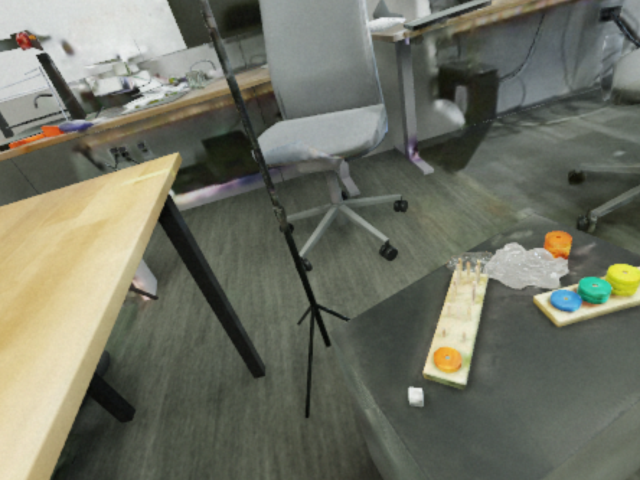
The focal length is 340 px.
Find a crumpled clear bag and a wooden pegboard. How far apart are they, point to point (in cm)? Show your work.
Crumpled clear bag: pixel (535, 263), depth ~ 53.0 cm
Wooden pegboard: pixel (469, 304), depth ~ 52.8 cm
Difference across the image ~ 12.4 cm
Depth difference = 53.0 - 52.8 = 0.2 cm
Distance = sqrt(difference across the image**2 + depth difference**2) = sqrt(12.4**2 + 0.2**2) = 12.4 cm
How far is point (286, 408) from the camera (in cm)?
101.8
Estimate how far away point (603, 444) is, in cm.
40.7
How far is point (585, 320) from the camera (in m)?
0.473
